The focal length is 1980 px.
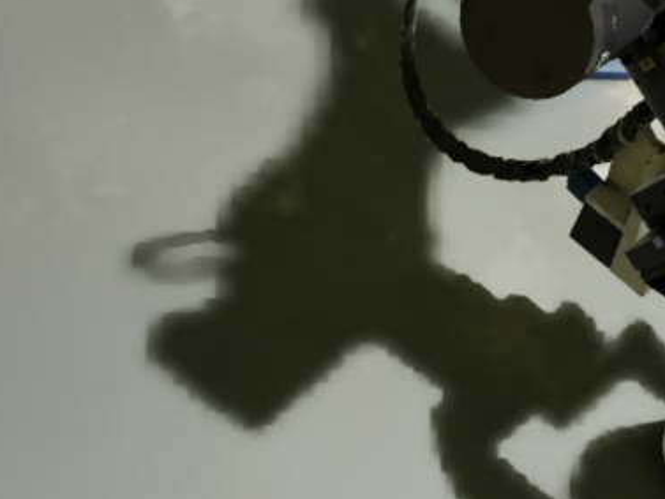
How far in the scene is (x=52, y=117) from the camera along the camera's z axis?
3.158ft

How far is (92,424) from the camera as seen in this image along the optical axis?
0.855 m

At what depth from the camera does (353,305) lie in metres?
0.933

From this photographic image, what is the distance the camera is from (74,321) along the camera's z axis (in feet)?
2.912

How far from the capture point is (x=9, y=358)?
0.866 meters

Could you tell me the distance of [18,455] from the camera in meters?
0.836

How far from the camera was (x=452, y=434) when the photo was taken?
89.8 cm

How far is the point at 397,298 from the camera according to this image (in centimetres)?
94.2

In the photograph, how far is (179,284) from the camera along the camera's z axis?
91.6 centimetres
